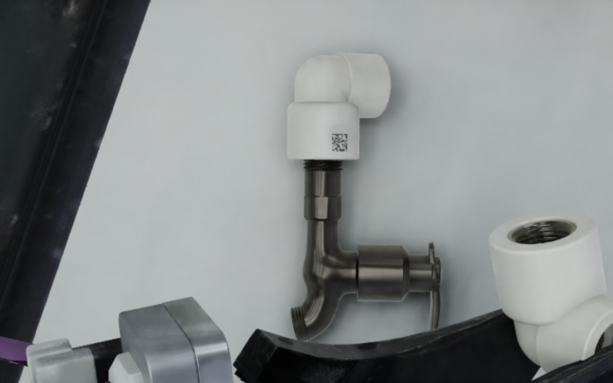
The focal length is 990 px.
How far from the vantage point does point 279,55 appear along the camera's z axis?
542 mm

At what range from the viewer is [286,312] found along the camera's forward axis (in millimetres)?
530

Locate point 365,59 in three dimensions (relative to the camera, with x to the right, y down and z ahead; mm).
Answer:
(31, -68, 511)

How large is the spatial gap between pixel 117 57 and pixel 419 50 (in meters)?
0.166

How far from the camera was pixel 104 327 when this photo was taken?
1.721ft

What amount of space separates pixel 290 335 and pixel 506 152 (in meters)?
0.154

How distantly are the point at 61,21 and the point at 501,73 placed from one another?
0.242 metres

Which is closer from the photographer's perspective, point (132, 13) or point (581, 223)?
point (581, 223)

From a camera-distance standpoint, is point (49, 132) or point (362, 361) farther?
point (49, 132)

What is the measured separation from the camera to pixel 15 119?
0.535 metres

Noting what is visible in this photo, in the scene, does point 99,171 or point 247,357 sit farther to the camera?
point 99,171

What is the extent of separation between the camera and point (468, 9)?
54.9 centimetres

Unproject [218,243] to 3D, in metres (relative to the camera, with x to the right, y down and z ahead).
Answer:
(-0.047, 0.028, 0.531)

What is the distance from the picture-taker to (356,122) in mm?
506

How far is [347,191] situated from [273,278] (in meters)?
0.061

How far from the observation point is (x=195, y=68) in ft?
1.769

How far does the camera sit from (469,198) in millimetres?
540

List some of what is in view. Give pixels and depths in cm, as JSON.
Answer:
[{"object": "dark metal water faucet", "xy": [326, 269], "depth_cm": 50.7}, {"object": "white pipe fitting", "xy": [548, 312], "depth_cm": 33.6}]
